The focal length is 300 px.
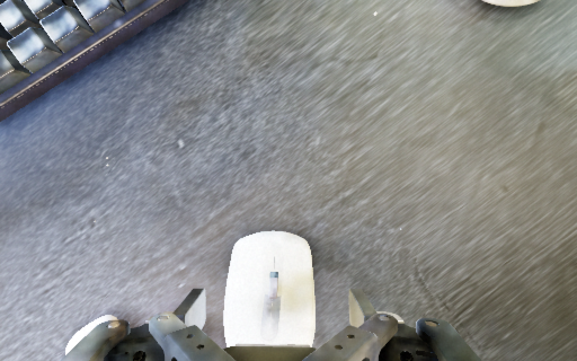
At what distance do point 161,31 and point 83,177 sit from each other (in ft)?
0.393

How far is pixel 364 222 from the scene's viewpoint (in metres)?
0.219

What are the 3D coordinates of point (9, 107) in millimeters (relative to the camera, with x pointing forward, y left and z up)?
(199, 186, 49)

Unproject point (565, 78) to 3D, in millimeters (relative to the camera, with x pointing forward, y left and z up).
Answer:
(217, -201, 74)

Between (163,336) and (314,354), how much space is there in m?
0.061

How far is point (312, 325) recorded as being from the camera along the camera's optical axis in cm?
19.3

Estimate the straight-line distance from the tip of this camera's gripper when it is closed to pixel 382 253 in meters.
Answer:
0.083

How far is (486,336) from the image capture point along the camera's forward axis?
0.730 ft

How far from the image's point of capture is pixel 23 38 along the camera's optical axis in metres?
0.179

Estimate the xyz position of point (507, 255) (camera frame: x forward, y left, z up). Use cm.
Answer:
(22.1, -16.2, -5.5)

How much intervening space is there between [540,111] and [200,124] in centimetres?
24.8

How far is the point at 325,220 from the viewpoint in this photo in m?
0.219

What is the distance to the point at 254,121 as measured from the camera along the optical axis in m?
0.216

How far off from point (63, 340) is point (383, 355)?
229mm

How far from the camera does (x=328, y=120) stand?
0.217m

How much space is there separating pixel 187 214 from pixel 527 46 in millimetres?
276

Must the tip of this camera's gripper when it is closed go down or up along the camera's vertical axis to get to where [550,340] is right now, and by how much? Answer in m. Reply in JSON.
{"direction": "down", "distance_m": 0.044}

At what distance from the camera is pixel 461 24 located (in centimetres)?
21.6

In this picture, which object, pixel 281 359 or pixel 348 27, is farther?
pixel 348 27

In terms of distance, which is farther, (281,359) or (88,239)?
(88,239)

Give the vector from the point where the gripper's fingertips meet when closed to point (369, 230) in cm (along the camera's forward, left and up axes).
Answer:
(2.7, -6.6, 3.8)

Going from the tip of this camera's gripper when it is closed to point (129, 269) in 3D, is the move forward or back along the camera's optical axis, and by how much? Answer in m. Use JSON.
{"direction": "forward", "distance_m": 0.026}

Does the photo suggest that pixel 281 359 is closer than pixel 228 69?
Yes

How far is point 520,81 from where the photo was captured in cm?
21.7

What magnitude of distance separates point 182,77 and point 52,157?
0.362ft
